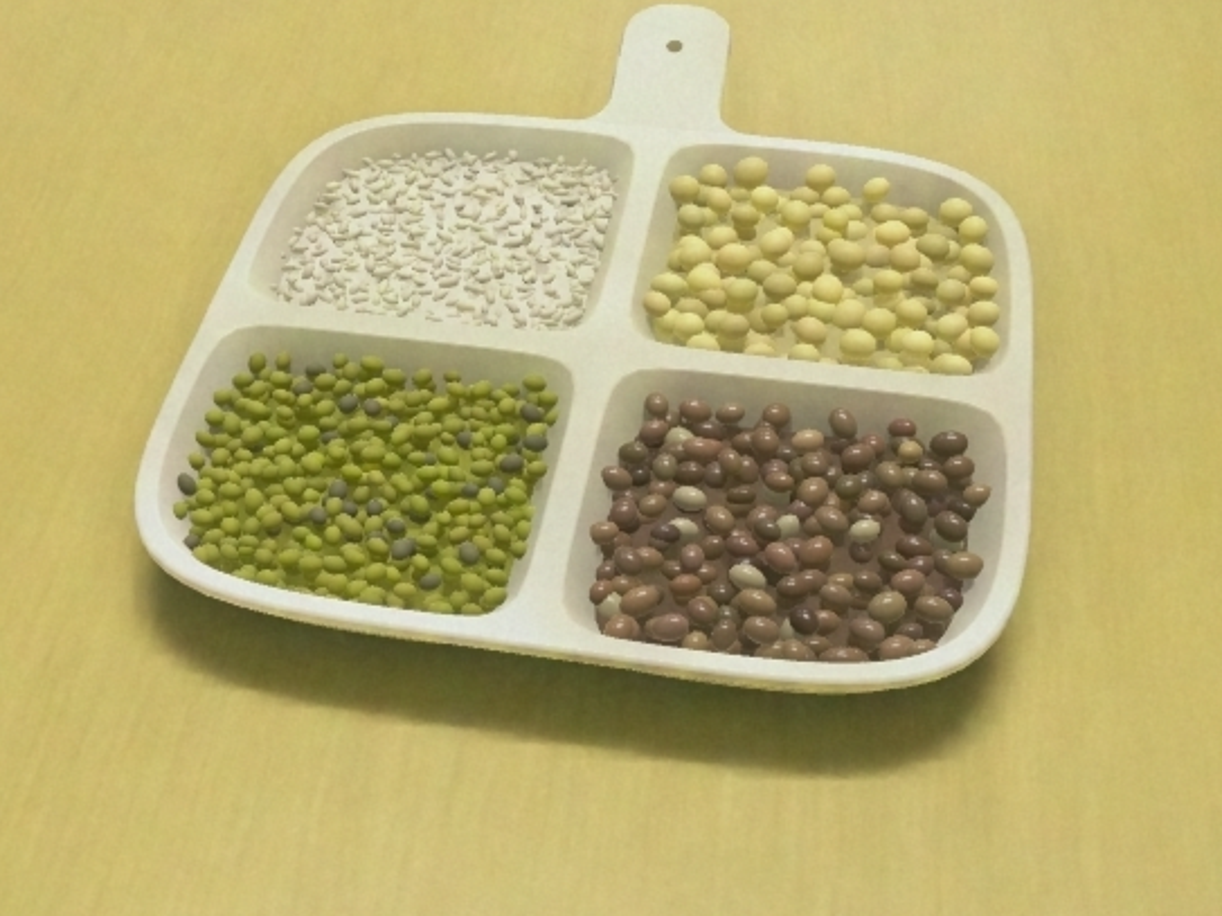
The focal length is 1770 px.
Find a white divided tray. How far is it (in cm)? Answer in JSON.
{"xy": [590, 361], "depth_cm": 34.3}
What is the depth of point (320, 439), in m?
0.343
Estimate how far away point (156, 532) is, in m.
0.318
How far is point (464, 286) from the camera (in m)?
0.369
